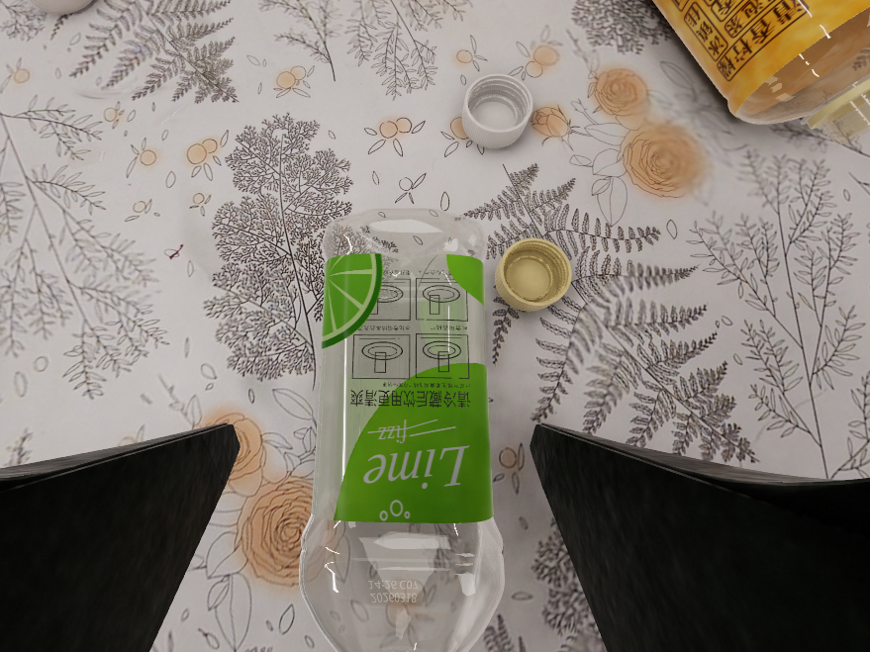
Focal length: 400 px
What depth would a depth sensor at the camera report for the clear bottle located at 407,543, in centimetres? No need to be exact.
11 cm
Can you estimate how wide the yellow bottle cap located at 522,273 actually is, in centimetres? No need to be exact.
3 cm
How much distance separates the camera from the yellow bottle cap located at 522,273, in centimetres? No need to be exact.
18 cm
